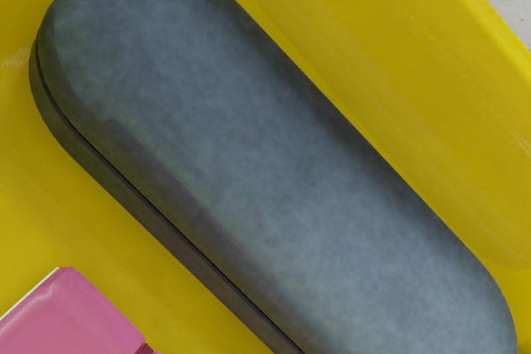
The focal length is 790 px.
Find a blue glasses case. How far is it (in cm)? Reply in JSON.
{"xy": [249, 226], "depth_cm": 19.6}
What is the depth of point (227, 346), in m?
0.22
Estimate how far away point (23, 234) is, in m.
0.20
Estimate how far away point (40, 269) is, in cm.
20.0
